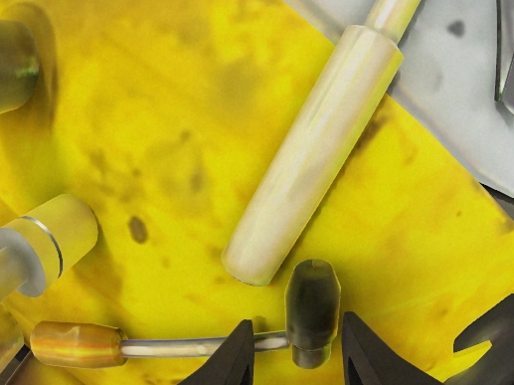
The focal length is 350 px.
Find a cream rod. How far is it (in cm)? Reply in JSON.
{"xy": [256, 258], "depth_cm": 9.4}
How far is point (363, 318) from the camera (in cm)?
11.7
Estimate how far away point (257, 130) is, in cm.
9.8
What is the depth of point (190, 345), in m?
0.113
